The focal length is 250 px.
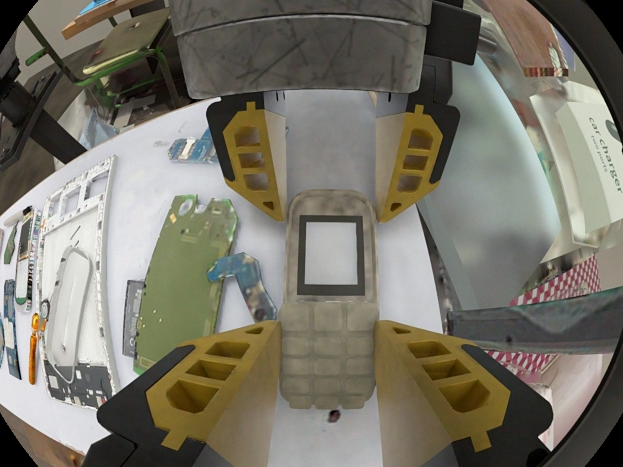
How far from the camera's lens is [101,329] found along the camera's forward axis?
0.12 m

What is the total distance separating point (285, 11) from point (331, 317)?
9.2 centimetres

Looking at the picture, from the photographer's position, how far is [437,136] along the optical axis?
0.09 meters

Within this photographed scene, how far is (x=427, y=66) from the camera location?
0.236 ft

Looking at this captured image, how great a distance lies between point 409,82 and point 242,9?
27mm

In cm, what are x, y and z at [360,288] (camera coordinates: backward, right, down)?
(-12.7, 2.6, 2.9)

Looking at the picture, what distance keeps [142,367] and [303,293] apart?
11.4 centimetres

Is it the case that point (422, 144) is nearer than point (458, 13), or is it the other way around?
point (458, 13)

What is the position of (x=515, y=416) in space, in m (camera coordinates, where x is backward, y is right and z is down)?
(-0.026, 0.038, 0.034)

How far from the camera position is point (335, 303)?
9.2 centimetres

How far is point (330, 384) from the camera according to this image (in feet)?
0.29

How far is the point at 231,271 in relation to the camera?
12.8 centimetres

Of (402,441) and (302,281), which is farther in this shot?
(302,281)

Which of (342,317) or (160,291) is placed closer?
(342,317)

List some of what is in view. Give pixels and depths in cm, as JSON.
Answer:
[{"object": "opened phone component", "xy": [30, 221], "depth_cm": 15.1}, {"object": "grey rubber keypad", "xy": [344, 353], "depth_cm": 9.0}, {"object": "grey white phone housing", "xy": [69, 250], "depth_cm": 14.0}, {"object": "small blue circuit board", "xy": [250, 276], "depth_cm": 12.9}]

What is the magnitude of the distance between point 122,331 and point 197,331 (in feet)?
0.20

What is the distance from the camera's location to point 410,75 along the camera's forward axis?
3.0cm

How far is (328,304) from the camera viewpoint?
91mm
